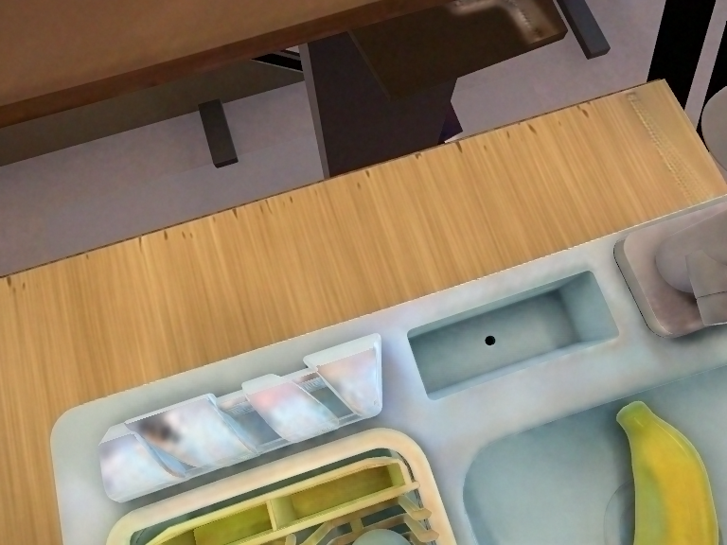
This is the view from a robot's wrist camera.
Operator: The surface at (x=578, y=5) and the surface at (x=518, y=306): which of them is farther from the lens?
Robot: surface at (x=578, y=5)
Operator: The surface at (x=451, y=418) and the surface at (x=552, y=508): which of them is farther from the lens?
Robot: surface at (x=552, y=508)
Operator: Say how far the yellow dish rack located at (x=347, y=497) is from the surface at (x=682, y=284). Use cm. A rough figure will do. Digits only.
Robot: 18
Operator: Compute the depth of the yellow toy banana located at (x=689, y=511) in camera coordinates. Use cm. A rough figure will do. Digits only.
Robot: 21
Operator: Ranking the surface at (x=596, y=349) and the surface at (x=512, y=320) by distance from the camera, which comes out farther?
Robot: surface at (x=512, y=320)
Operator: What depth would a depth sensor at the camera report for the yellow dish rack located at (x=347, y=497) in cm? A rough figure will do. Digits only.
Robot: 22
